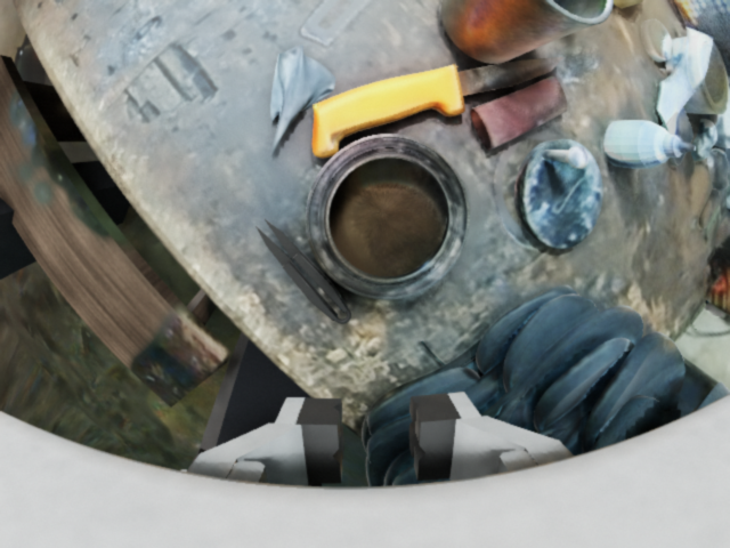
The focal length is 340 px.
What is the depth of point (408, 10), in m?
0.205
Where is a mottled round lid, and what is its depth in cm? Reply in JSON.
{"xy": [552, 211], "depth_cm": 25.6}
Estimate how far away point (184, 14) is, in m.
0.181
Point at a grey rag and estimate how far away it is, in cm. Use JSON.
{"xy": [294, 86], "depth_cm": 20.3}
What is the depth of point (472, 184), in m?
0.257
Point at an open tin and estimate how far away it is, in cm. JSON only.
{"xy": [368, 206], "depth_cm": 24.5}
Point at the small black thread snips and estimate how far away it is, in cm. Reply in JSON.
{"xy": [306, 289], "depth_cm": 25.8}
